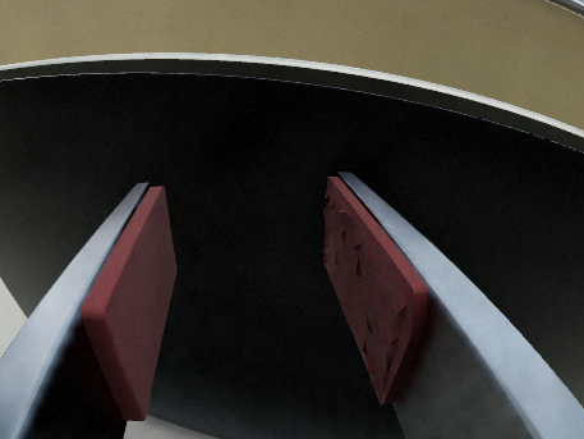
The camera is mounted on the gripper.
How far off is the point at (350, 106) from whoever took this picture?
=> Somewhere near 6.8 centimeters.
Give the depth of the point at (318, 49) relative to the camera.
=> Looks like 30.6 centimeters.
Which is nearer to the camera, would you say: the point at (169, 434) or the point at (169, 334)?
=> The point at (169, 334) is nearer.
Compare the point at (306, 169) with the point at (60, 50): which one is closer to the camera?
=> The point at (306, 169) is nearer the lens.
